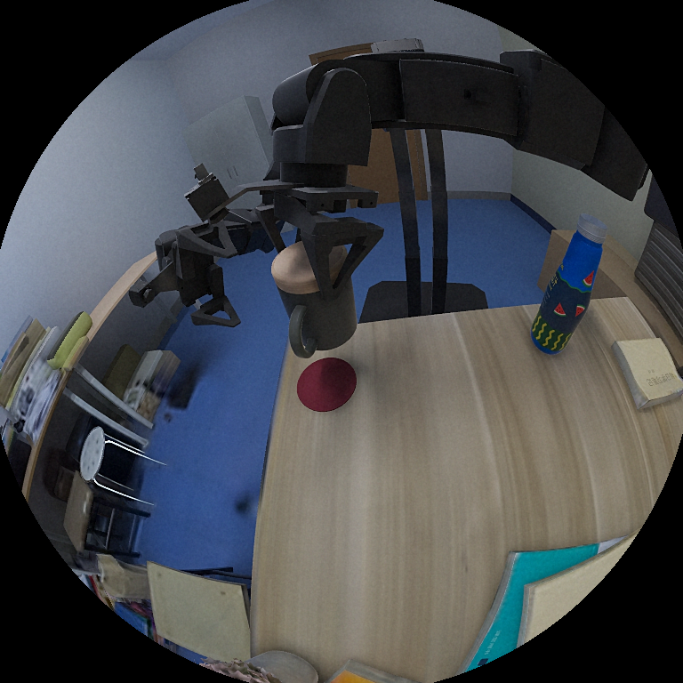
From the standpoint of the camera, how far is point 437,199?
22.32 inches

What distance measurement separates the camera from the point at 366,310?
3.748 ft

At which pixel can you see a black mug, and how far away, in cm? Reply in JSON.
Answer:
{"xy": [297, 299], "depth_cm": 22.1}

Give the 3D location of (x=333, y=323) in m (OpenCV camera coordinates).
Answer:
(-0.008, -0.019, 0.251)

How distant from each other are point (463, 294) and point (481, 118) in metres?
1.067

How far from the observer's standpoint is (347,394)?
0.337 m

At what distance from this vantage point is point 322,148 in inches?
5.02

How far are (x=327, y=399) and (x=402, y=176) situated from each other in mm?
603

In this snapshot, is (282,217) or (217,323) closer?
(282,217)

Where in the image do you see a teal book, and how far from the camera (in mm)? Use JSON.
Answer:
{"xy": [514, 555], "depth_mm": 136}

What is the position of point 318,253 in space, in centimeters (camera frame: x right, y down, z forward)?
(-1.6, -6.1, 16.2)

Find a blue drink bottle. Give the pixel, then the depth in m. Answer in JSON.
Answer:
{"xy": [563, 299], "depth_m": 0.219}

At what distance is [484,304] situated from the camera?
1.000 metres

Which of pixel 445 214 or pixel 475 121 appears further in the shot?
pixel 445 214

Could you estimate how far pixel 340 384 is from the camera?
35.0cm

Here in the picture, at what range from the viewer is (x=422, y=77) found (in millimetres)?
102

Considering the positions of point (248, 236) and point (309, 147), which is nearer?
point (309, 147)

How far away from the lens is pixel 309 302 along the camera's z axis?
0.731ft

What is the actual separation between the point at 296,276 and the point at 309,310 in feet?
0.125

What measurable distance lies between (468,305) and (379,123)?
1.032 m

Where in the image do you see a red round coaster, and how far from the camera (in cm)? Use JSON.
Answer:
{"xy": [326, 393], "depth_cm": 34.5}
